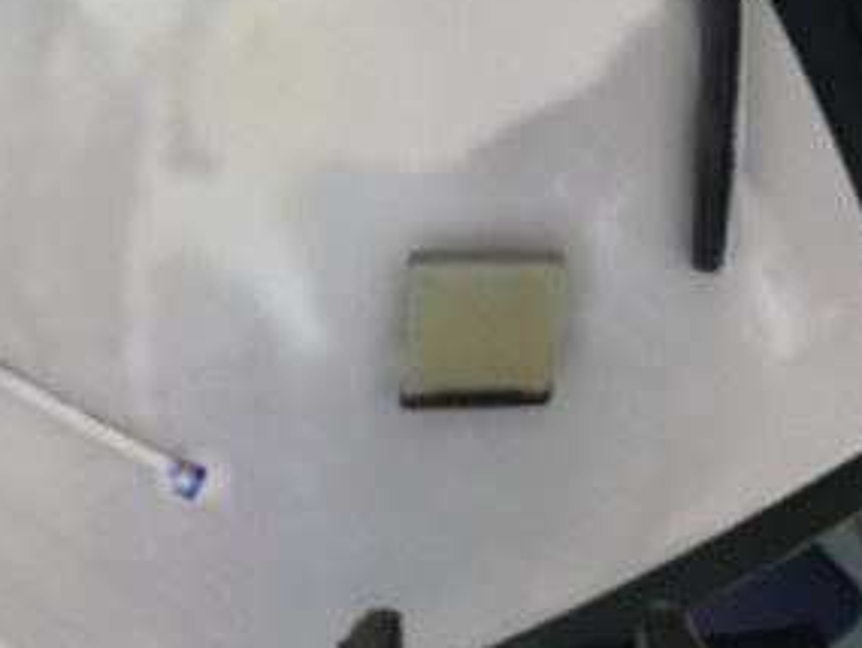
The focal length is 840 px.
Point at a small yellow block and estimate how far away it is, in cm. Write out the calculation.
Pixel: (491, 349)
Edge pixels: (405, 331), (559, 331)
Apparent size = 559 - 405 = 154 px
Physical size ≈ 3.2 cm
Depth = focal length × physical size / apparent size = 840 × 3.2 / 154 = 17.5 cm
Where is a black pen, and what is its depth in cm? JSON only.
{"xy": [724, 174], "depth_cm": 16.1}
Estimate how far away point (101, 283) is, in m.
0.17
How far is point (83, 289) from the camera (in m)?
0.17
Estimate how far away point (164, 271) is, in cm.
17.4
